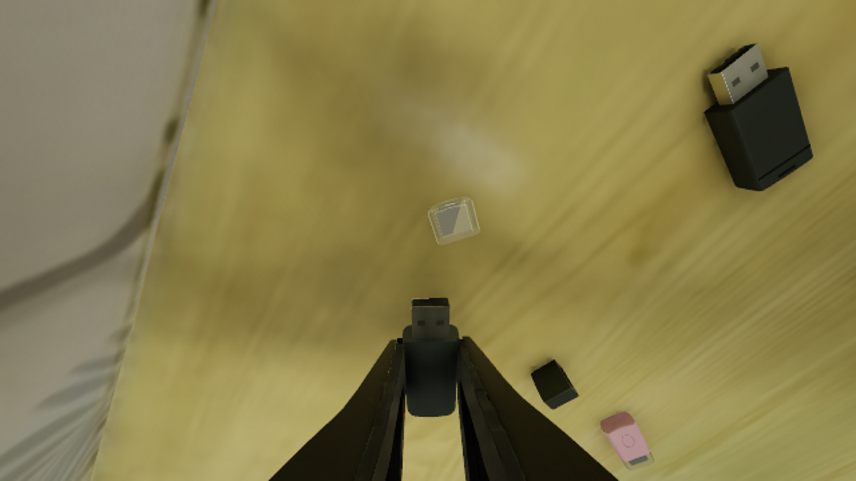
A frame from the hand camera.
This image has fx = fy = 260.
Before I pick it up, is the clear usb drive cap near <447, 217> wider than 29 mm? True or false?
False.
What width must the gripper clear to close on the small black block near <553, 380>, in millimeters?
Around 17 mm across.
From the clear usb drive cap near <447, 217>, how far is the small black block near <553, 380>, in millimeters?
It's about 108 mm.
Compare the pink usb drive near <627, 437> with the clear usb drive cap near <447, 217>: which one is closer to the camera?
The clear usb drive cap, I think.
